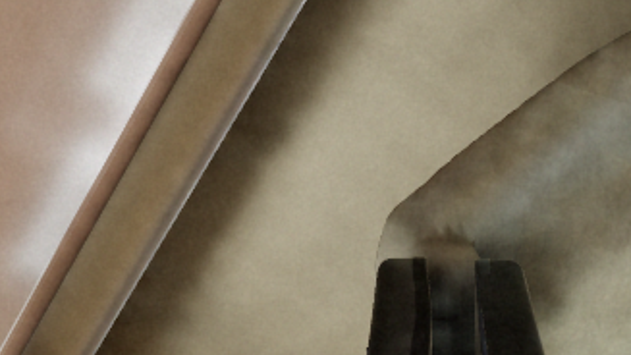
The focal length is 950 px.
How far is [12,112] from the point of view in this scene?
92mm

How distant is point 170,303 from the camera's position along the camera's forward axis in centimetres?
24.3

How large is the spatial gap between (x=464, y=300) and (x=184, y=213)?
0.119 metres

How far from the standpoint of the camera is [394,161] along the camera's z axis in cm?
22.0

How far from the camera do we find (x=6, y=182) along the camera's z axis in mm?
94

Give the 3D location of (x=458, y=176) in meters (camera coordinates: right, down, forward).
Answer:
(0.022, 0.000, 0.142)

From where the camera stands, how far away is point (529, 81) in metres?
0.209

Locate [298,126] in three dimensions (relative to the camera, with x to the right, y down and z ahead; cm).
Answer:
(-0.4, -1.2, 22.1)

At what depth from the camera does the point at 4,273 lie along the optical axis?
3.87 inches

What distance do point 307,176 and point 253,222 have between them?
1.8 centimetres

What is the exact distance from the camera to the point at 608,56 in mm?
142

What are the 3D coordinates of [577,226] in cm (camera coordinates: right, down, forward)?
(3.9, 0.7, 13.9)

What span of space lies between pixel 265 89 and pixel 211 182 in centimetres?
2.7

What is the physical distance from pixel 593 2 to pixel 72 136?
14.0 centimetres

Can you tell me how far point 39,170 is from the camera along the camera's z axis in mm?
93

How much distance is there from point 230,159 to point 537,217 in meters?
0.104

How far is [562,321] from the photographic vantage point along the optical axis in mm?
144
